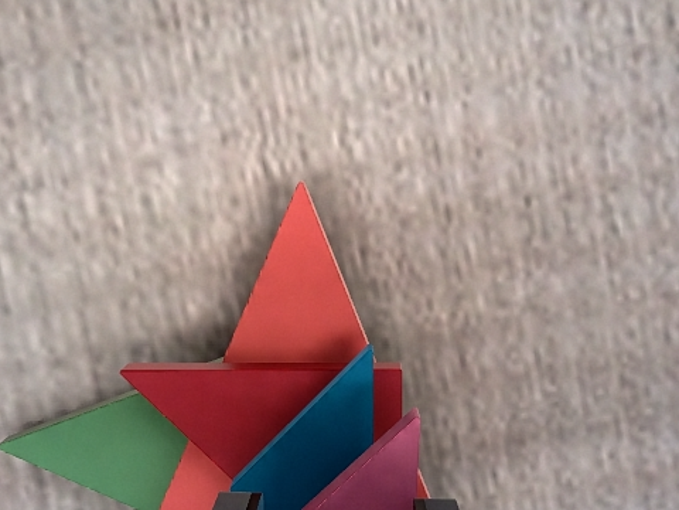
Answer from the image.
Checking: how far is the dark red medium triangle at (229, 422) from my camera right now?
0.175 meters
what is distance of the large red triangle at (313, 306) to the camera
0.178 meters
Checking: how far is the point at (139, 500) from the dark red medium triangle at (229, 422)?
0.029 meters
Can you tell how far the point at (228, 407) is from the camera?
0.175 meters
